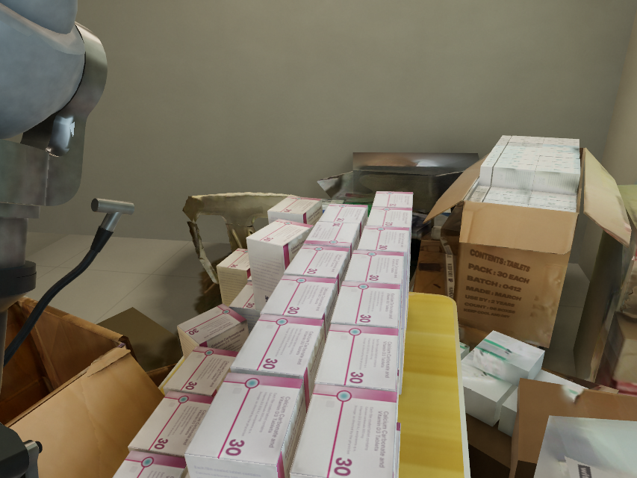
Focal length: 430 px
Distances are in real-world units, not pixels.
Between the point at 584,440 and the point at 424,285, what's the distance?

76.3 cm.

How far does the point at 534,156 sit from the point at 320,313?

100.6 cm.

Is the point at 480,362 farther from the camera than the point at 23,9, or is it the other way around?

The point at 480,362.

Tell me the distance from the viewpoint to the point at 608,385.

96.3 cm.

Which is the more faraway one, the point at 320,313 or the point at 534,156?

The point at 534,156.

